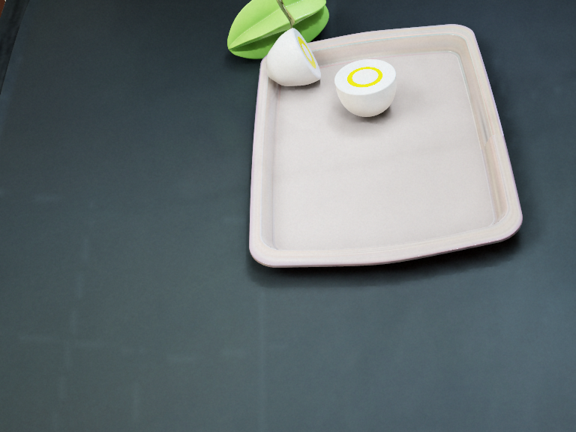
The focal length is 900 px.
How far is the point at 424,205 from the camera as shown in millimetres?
513

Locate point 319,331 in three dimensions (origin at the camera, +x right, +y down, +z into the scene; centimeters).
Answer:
(1.6, 5.9, 46.2)

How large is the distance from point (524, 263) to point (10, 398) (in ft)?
0.903

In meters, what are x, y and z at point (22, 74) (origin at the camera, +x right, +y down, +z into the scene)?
(-0.206, -0.110, 0.703)

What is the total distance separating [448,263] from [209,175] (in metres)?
0.170

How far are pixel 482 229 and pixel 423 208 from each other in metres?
0.045

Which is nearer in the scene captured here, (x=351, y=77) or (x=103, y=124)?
(x=351, y=77)

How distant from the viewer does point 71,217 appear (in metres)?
0.564

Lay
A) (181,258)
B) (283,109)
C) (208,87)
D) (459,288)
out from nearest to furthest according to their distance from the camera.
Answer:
(459,288), (181,258), (283,109), (208,87)

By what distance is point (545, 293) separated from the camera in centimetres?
45.4

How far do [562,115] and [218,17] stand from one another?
0.291 meters

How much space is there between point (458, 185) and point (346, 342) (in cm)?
12.6

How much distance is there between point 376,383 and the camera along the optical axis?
43.2 centimetres

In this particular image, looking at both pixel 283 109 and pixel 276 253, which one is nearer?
pixel 276 253

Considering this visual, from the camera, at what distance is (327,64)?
0.634m

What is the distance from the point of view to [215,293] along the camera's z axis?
49.4 centimetres

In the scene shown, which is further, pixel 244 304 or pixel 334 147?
pixel 334 147

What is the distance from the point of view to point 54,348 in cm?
48.5

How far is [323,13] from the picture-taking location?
2.146ft

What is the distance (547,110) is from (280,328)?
22.5 centimetres

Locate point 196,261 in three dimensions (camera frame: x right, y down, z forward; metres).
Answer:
(-0.052, 0.026, 0.515)

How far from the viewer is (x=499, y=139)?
52.7cm

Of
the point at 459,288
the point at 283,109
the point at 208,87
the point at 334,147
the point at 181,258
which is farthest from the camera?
the point at 208,87
